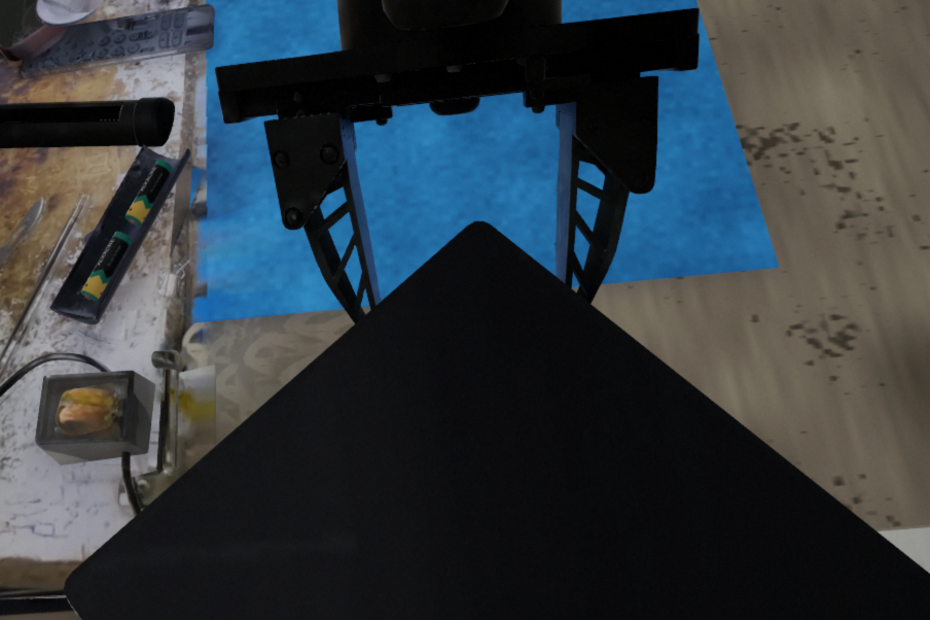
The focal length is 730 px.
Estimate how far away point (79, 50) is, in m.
0.503
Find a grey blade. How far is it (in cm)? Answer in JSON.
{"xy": [20, 231], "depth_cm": 45.5}
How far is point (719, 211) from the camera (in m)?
0.405
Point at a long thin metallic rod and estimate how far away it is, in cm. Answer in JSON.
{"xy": [64, 238], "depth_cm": 44.9}
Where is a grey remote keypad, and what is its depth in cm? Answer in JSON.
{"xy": [148, 42], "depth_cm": 49.6}
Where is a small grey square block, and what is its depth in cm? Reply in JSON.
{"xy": [85, 407], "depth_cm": 38.1}
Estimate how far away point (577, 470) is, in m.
0.199
